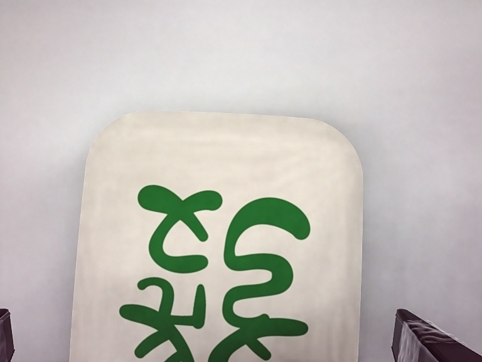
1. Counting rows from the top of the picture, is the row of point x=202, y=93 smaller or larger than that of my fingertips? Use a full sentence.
The row number is smaller for point x=202, y=93.
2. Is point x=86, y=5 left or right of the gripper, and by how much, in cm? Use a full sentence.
Laterally, point x=86, y=5 lies away from the gripper tips by 6 centimetres to the left.
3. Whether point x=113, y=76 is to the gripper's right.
No.
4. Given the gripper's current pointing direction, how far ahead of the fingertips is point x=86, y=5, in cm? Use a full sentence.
The axial distance from the jaws to point x=86, y=5 is 13 centimetres.
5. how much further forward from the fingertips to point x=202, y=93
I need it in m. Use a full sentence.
The axial distance from the jaws to point x=202, y=93 is 0.11 metres.
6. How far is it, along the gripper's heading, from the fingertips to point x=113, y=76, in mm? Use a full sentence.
The forward offset of point x=113, y=76 from the gripper's fingertips along the approach axis is 113 millimetres.
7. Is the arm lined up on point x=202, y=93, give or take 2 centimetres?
No.
